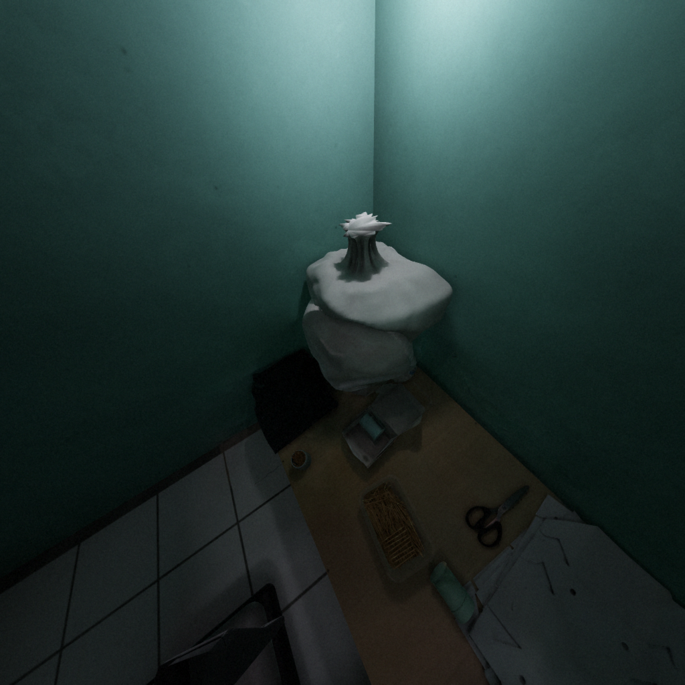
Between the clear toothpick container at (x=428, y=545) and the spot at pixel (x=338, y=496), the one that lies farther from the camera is the spot at pixel (x=338, y=496).
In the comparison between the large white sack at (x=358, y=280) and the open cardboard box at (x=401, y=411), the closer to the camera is the large white sack.
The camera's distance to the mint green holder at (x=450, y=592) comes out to 0.410 m.
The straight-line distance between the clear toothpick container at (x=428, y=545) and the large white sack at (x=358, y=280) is 0.631 m.
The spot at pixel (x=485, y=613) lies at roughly 0.412 m from the camera.
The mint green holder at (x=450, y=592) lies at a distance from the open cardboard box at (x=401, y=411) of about 0.366 m.
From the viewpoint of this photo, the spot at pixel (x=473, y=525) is 0.498 m away.
